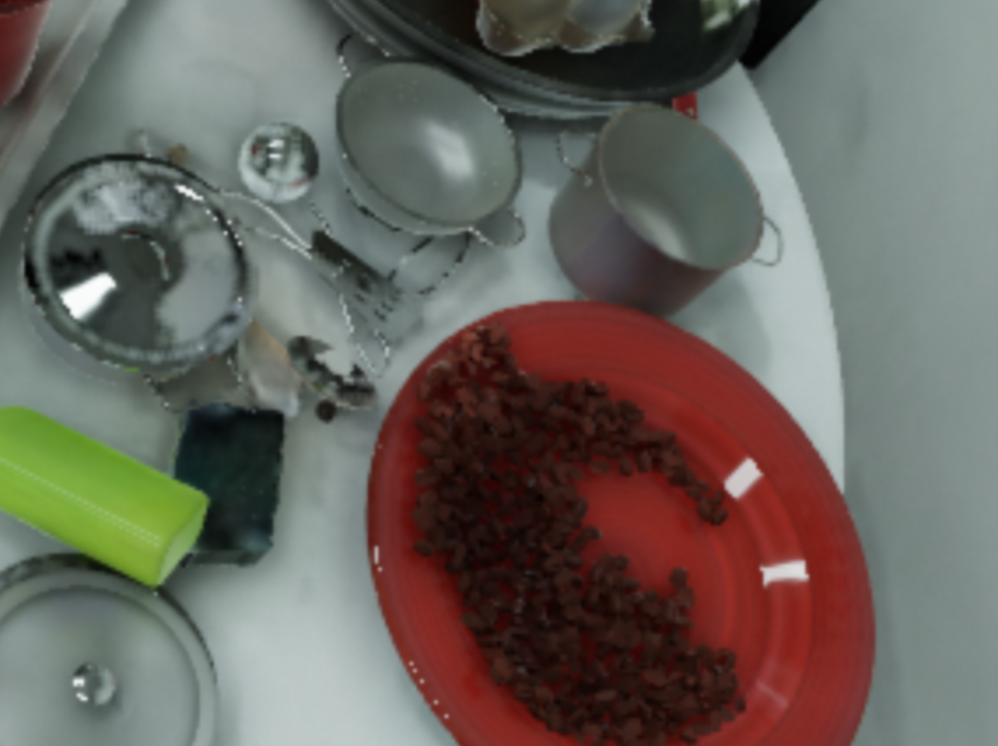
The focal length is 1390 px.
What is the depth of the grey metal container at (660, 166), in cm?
72.5
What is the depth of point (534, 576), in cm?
58.6
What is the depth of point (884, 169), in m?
0.935
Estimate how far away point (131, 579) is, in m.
0.485
